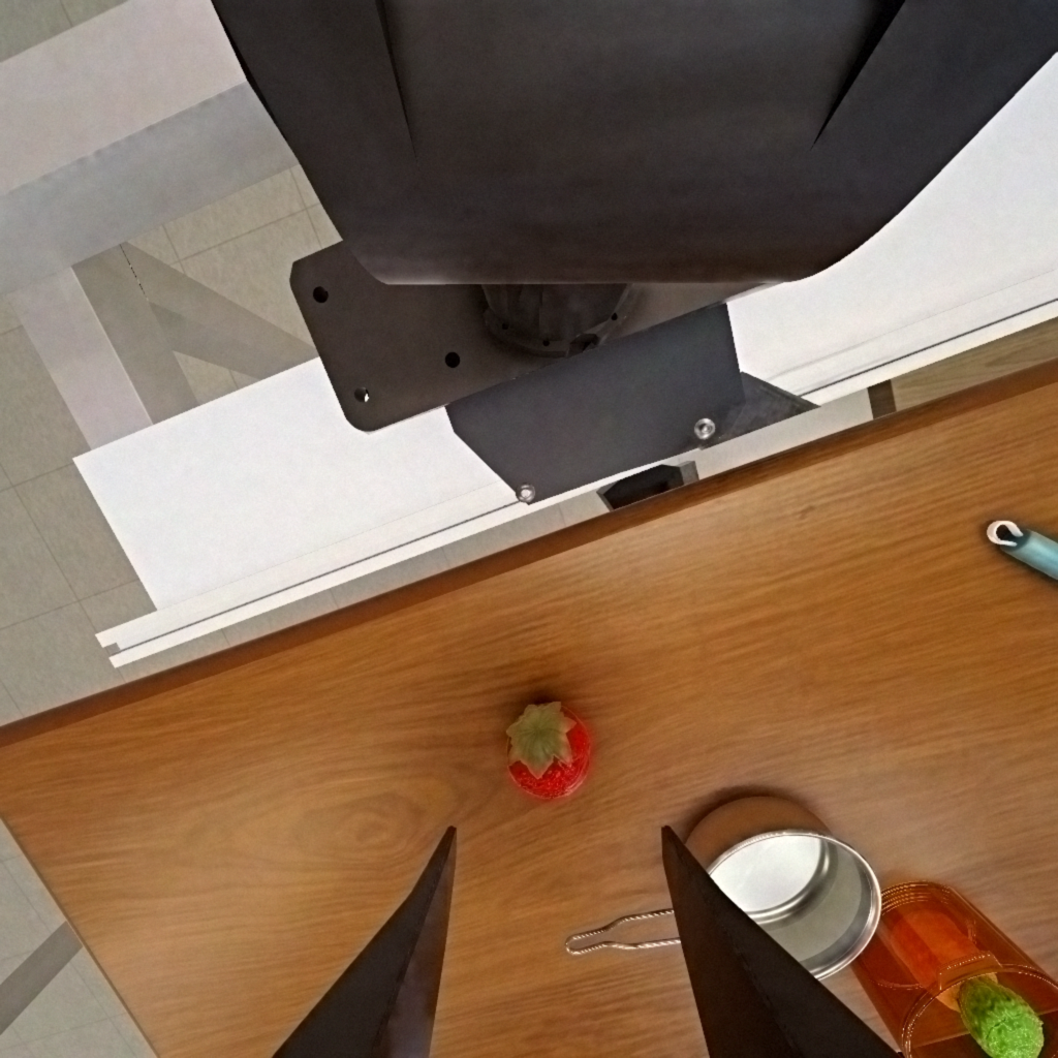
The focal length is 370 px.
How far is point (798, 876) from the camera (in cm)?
21.7
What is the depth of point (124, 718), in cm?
20.2
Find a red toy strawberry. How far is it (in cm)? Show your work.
Location: (541, 728)
Edges: (506, 750), (589, 750)
Apparent size = 589 - 506 = 83 px
True size ≈ 3.9 cm
Depth = focal length × true size / apparent size = 370 × 3.9 / 83 = 17.4 cm
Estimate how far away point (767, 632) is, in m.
0.19
